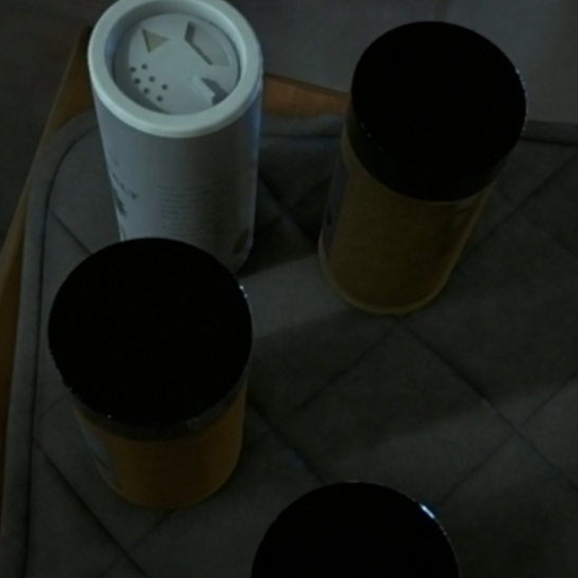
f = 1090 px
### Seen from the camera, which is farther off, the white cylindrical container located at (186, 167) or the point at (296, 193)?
The point at (296, 193)

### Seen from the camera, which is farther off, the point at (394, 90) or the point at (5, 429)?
The point at (5, 429)

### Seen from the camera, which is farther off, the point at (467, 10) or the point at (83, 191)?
The point at (467, 10)

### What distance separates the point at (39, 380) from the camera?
Roughly 32.8 centimeters

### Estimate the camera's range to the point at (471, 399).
Roughly 33.4 centimeters

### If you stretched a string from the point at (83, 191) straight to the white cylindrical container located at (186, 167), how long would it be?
Roughly 9.0 centimeters

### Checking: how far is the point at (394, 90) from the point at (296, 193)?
Roughly 9.5 centimeters

